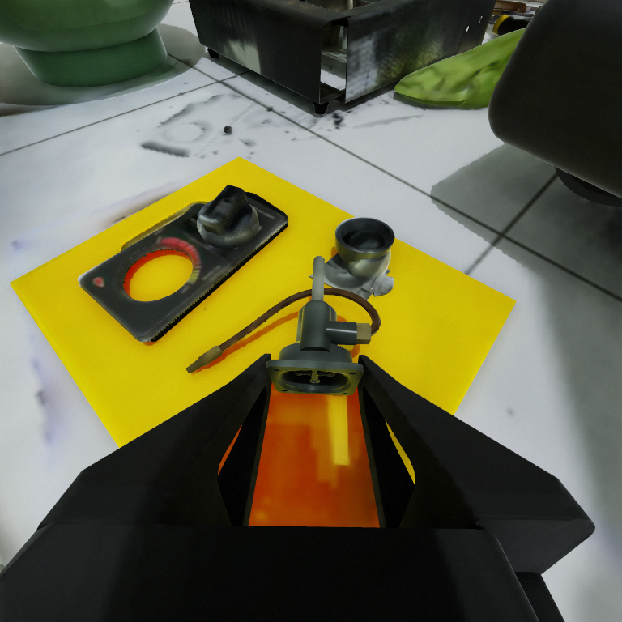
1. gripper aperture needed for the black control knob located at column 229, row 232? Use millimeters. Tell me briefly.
roughly 40 mm
